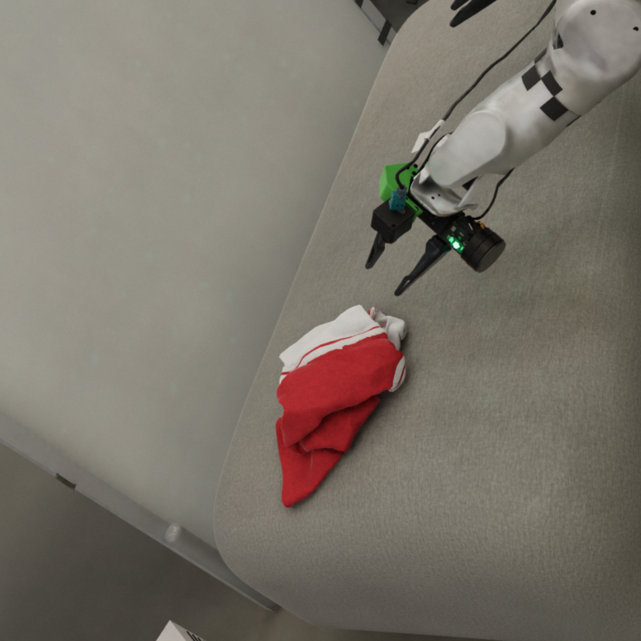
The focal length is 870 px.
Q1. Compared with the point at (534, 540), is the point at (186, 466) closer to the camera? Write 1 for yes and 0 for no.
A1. 0

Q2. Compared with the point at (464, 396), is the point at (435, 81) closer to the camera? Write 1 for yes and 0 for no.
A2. 0

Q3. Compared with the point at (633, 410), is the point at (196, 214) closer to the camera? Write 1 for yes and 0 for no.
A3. 0

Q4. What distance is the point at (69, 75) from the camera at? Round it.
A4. 1.3 meters

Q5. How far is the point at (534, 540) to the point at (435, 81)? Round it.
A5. 0.8 meters

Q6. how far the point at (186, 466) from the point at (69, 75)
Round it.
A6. 0.6 meters

